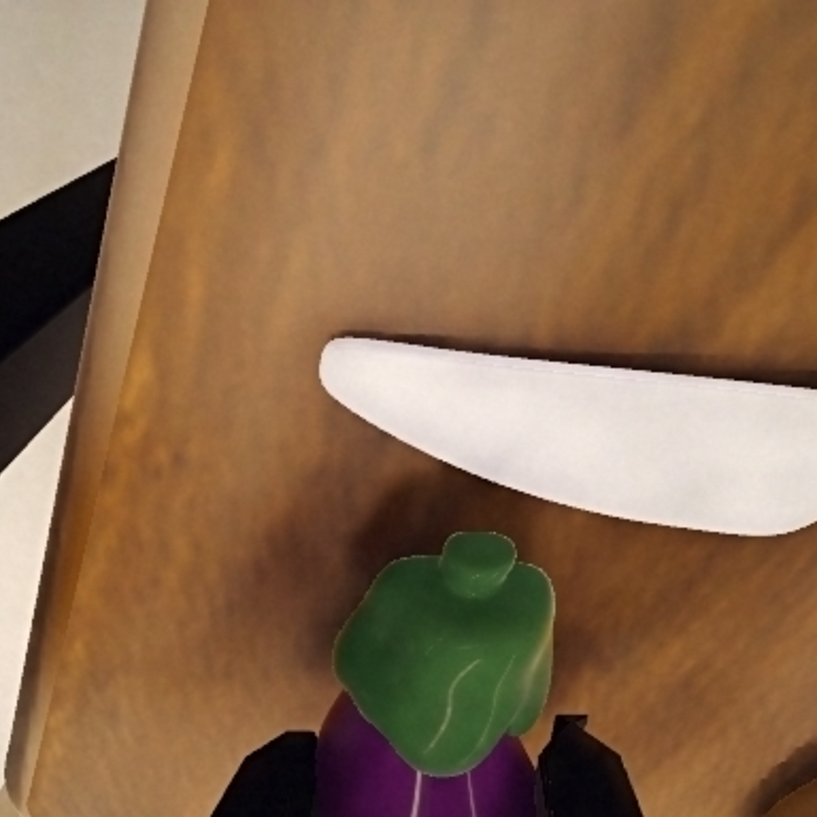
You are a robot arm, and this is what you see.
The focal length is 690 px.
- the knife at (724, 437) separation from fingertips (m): 0.067
